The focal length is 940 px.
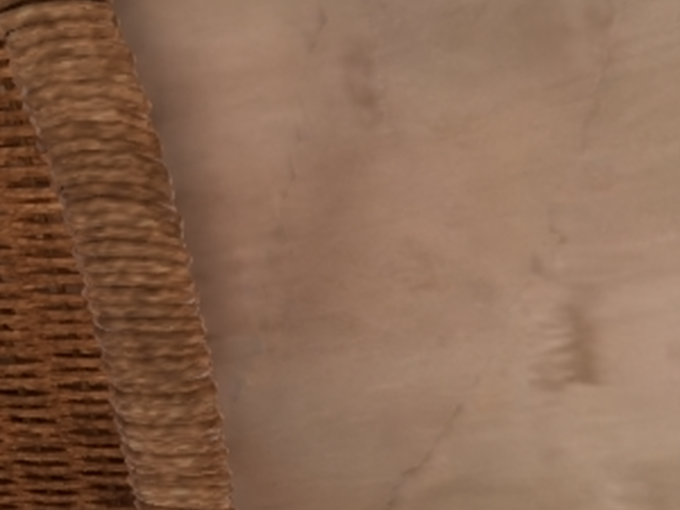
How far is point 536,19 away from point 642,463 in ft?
0.369

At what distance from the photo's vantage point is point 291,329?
0.250 meters

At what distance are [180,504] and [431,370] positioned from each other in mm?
89

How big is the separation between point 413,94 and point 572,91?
0.117 feet

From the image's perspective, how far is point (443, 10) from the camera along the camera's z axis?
0.211 meters

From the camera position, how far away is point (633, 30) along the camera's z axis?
0.201 meters

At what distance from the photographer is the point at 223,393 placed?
26.4 cm

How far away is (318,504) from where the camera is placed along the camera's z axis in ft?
0.879

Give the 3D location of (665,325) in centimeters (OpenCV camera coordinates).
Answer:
(7.7, 1.7, 22.0)

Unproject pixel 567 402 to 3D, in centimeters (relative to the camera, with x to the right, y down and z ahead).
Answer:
(5.8, 3.7, 23.4)

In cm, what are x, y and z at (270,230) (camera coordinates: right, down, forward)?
(-1.7, -0.6, 24.2)

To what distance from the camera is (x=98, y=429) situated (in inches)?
10.85

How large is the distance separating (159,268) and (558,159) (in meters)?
0.099

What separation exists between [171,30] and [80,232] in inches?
3.40

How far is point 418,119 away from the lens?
221 millimetres

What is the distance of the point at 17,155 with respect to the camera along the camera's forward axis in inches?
9.76

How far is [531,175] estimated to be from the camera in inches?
8.57
